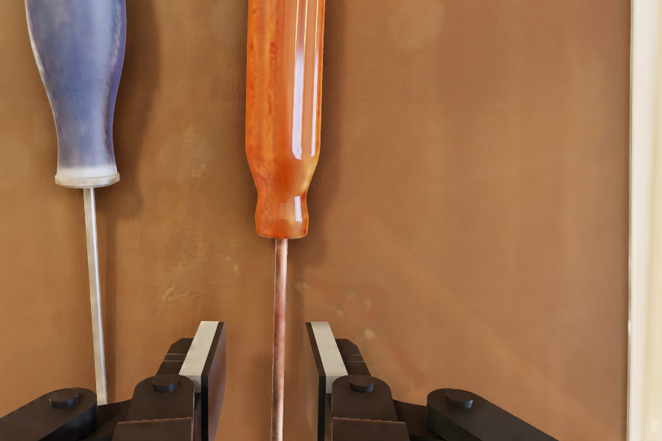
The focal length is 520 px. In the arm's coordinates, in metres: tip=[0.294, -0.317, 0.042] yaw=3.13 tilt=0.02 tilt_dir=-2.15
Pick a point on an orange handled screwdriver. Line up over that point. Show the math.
Orange handled screwdriver: pixel (275, 54)
Spot straight below the gripper: (263, 322)
Gap right in the image ≈ 0.002 m
Gap up in the image ≈ 0.086 m
Image right, in the arm's axes = (cos(yaw), sin(yaw)) = (cos(3.13), sin(3.13)) = (-1.000, 0.012)
Image up, in the arm's axes = (-sin(yaw), cos(yaw)) = (-0.012, -1.000)
Move = gap right · image right + gap up · image up = 0.002 · (-1.000, 0.012) + 0.086 · (-0.012, -1.000) = (-0.003, -0.086) m
Target = tip + move = (0.294, -0.317) + (-0.003, -0.086) = (0.291, -0.403) m
Length of the move = √((-0.003)² + (-0.086)²) = 0.086 m
Already lined up (within 0.02 m)? 0.086 ≥ 0.02, so no
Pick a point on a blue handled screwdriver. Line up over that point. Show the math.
Blue handled screwdriver: pixel (92, 4)
Spot straight below the gripper: (263, 322)
Gap right in the image ≈ -0.048 m
Gap up in the image ≈ 0.098 m
Image right, in the arm's axes = (cos(yaw), sin(yaw)) = (cos(3.13), sin(3.13)) = (-1.000, 0.012)
Image up, in the arm's axes = (-sin(yaw), cos(yaw)) = (-0.012, -1.000)
Move = gap right · image right + gap up · image up = -0.048 · (-1.000, 0.012) + 0.098 · (-0.012, -1.000) = (0.047, -0.099) m
Target = tip + move = (0.294, -0.317) + (0.047, -0.099) = (0.341, -0.416) m
Length of the move = √(0.047² + (-0.099)²) = 0.110 m
Already lined up (within 0.02 m)? 0.110 ≥ 0.02, so no
